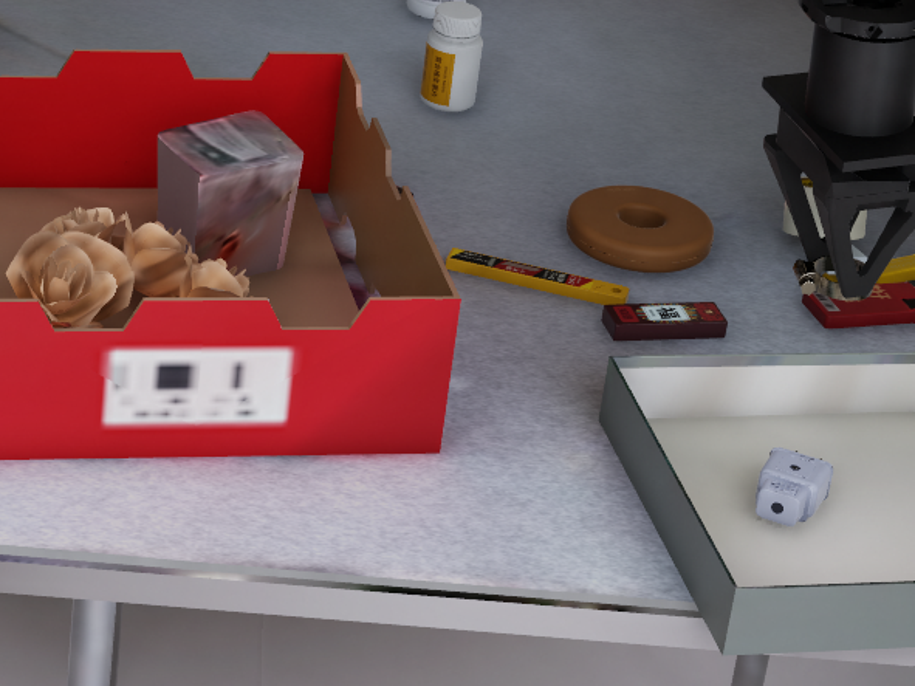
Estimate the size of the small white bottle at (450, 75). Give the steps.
True size ≈ 4.9 cm
Edge pixels: (446, 111), (455, 37)
Apparent size = √((455 − 446)² + (111 − 37)²) = 75 px
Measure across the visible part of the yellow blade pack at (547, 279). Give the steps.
True size ≈ 10.7 cm
Edge pixels: (445, 257), (628, 298)
Apparent size = √((628 − 445)² + (298 − 257)²) = 188 px
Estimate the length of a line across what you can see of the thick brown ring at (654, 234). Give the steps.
True size ≈ 8.6 cm
Edge pixels: (567, 229), (713, 229)
Apparent size = 713 − 567 = 146 px
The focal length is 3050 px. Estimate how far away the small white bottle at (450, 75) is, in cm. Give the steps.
Depth = focal length × true size / apparent size = 3050 × 4.9 / 75 = 199.3 cm
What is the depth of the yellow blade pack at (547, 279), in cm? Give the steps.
Depth = focal length × true size / apparent size = 3050 × 10.7 / 188 = 173.6 cm
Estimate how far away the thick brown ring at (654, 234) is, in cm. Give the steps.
Depth = focal length × true size / apparent size = 3050 × 8.6 / 146 = 179.7 cm
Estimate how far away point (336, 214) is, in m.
1.796
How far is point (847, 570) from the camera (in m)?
1.510
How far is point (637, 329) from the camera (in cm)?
169.4
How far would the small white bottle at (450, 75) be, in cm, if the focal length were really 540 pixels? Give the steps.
Depth = focal length × true size / apparent size = 540 × 4.9 / 75 = 35.3 cm
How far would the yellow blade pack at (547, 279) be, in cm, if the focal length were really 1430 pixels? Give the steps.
Depth = focal length × true size / apparent size = 1430 × 10.7 / 188 = 81.4 cm
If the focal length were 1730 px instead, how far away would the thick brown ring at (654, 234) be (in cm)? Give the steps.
Depth = focal length × true size / apparent size = 1730 × 8.6 / 146 = 101.9 cm
